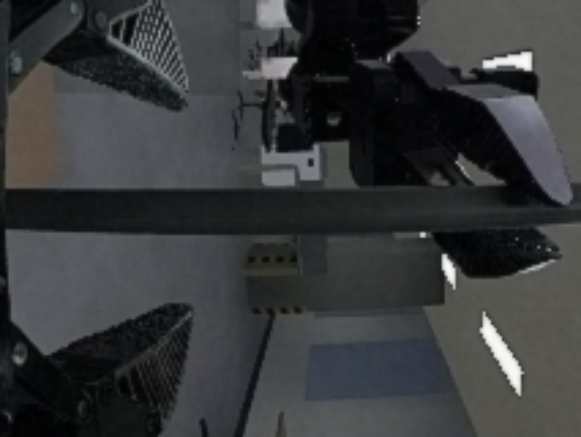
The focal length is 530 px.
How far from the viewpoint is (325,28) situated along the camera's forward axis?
0.335 meters

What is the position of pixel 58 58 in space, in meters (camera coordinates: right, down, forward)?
(-0.067, -0.043, 0.136)

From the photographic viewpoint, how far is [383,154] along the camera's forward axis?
287mm

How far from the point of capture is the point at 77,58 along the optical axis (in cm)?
13.7

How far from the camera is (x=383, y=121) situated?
0.914ft

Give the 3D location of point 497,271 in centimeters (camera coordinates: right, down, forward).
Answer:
(8.4, 2.3, 20.4)

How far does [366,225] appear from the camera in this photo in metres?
0.194

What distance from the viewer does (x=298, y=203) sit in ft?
0.638

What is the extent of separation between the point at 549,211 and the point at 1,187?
18.3 centimetres

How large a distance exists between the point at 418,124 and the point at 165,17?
142 mm

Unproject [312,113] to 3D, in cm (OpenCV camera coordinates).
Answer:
(1.4, -6.8, 33.6)

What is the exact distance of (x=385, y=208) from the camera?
192 mm

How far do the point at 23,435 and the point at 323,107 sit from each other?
0.276 metres

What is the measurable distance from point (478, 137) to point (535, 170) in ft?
0.102

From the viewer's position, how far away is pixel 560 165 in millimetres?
177

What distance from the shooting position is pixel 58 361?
136 millimetres
